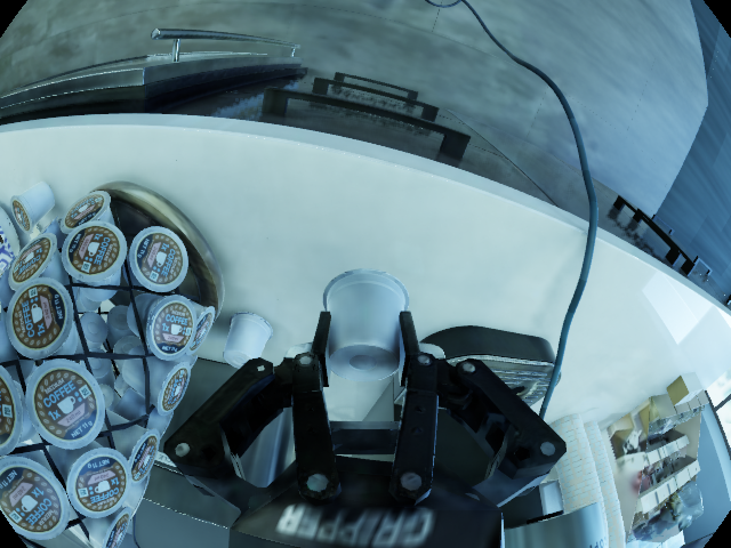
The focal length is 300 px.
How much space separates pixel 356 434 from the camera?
10.1 centimetres

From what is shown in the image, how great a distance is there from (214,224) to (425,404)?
0.219 metres

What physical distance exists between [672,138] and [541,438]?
67.05 inches

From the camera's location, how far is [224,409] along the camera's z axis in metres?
0.093

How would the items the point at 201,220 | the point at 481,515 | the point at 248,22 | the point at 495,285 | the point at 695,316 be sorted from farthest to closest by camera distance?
the point at 248,22 → the point at 695,316 → the point at 495,285 → the point at 201,220 → the point at 481,515

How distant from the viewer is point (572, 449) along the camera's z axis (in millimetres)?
433

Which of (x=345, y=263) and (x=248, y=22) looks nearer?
(x=345, y=263)

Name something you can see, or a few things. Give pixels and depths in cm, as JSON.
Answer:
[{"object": "coffee pod", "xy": [40, 329], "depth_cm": 9.3}]

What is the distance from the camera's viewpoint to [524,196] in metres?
0.231

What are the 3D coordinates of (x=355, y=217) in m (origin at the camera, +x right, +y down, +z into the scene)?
(-0.007, -0.043, 0.223)

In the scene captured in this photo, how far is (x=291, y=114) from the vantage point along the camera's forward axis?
28.1 cm

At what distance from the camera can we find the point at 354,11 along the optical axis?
0.690 metres

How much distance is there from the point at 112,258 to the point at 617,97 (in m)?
1.483

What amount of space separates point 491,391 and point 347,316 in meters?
0.075

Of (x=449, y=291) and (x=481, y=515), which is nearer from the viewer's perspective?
(x=481, y=515)

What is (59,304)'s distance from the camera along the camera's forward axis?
0.352ft

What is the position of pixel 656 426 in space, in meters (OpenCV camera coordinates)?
(0.801, 0.420, 0.466)

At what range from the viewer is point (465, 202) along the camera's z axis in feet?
0.691
